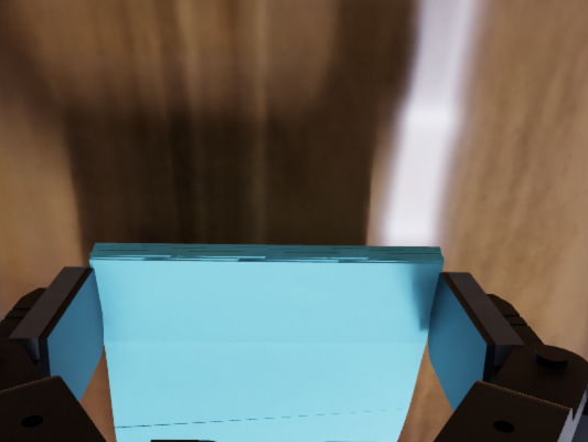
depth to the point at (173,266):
14 cm
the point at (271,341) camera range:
16 cm
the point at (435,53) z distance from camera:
16 cm
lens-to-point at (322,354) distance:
16 cm
